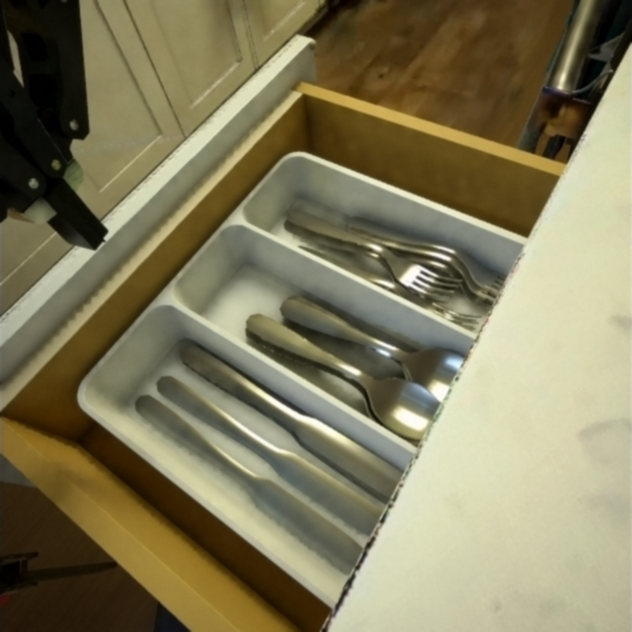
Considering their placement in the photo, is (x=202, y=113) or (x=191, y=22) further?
(x=202, y=113)

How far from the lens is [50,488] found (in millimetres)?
248

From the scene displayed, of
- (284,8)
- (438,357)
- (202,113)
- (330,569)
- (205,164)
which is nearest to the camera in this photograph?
(330,569)

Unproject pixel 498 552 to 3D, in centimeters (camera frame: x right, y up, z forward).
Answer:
(5.8, -7.6, 13.7)

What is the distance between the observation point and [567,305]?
0.573 ft

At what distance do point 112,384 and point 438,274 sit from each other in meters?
0.29

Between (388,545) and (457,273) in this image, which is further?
(457,273)

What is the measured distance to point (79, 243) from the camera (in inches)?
8.54

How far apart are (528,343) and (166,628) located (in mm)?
970

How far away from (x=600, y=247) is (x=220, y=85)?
1594 mm

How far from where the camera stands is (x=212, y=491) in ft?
0.97

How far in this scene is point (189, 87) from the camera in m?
1.40

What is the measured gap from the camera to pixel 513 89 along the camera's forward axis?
62.47 inches

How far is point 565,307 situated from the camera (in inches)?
6.86

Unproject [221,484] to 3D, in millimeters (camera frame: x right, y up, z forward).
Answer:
(-70, -125, 317)

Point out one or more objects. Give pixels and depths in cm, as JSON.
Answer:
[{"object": "knife", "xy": [357, 456], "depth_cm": 30.9}, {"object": "cabinet door", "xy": [200, 58], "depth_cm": 138.6}, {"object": "spoon", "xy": [404, 412], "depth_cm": 30.5}]

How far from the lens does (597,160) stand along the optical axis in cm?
20.9

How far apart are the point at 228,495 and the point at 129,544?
89 mm
